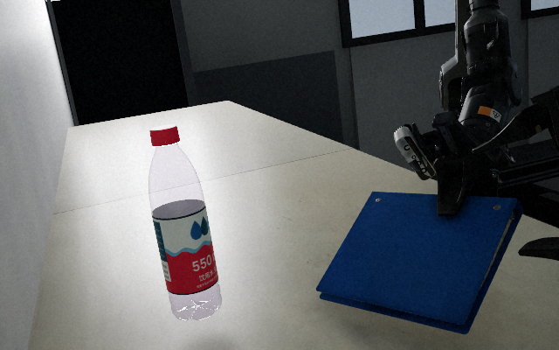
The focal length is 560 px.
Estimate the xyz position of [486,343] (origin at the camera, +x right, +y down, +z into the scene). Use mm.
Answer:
(202, 164, 545)

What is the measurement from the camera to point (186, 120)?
2134mm

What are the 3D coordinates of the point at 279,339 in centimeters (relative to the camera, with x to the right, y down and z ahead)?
(0.0, 17.7, 59.9)

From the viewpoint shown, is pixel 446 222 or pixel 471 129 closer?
pixel 446 222

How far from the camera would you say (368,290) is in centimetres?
59.7

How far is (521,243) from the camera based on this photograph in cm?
74.4

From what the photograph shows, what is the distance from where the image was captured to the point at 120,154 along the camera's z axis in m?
1.67

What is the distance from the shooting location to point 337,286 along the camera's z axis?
0.63 meters

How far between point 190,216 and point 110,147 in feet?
4.16

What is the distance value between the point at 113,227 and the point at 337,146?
2.006 ft

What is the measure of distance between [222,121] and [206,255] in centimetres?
139.7

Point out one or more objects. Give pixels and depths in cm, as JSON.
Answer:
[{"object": "water bottle", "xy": [165, 191], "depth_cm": 61.2}, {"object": "blue binder", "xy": [421, 270], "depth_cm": 57.5}]

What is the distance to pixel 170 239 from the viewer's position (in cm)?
62.6

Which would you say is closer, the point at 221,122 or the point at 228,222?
the point at 228,222

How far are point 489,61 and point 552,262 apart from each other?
263 mm

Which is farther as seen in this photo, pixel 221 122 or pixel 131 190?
pixel 221 122

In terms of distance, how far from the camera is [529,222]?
806 mm

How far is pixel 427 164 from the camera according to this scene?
28.20 inches
